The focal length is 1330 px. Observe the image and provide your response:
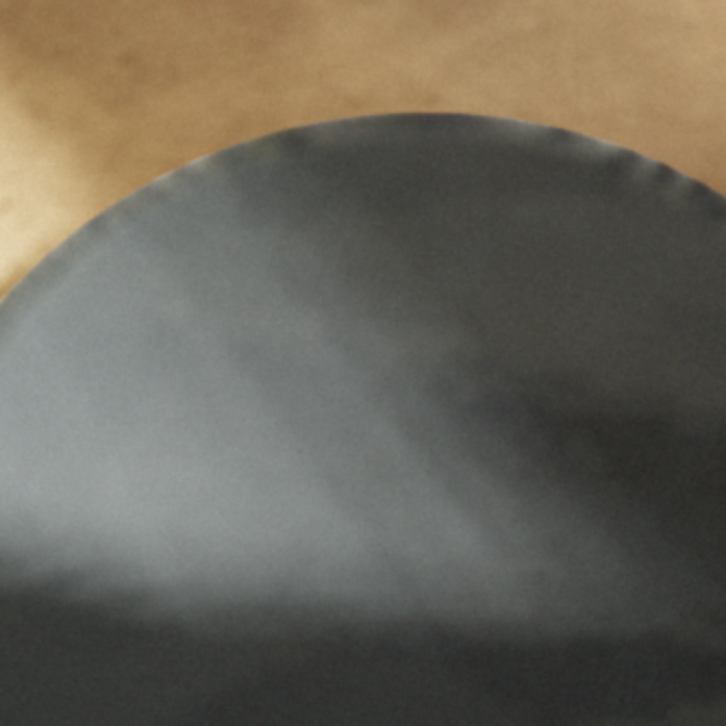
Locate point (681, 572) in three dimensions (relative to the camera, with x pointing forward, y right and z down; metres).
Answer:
(0.088, 0.021, 0.014)

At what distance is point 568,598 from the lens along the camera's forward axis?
0.087 meters

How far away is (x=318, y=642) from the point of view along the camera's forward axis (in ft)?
0.284

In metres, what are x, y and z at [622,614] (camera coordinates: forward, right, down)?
(0.087, 0.017, 0.017)

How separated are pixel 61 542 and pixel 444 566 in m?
0.026

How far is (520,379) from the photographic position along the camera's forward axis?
96 millimetres

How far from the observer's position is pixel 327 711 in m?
0.084

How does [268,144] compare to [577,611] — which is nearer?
[577,611]

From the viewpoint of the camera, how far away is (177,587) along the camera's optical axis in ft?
0.293

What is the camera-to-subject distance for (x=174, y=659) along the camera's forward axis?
0.087m

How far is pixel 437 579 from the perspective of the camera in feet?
0.290

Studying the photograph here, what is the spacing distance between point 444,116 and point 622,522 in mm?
39

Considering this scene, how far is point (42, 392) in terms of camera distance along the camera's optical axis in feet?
0.321

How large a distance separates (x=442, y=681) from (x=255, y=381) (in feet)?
0.086

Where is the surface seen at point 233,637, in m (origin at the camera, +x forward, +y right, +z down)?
(0.087, -0.008, 0.018)

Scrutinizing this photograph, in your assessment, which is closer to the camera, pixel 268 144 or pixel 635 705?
pixel 635 705

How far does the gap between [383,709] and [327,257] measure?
0.118 ft

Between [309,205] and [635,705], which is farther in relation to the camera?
[309,205]

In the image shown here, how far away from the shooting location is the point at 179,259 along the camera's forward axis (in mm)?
104
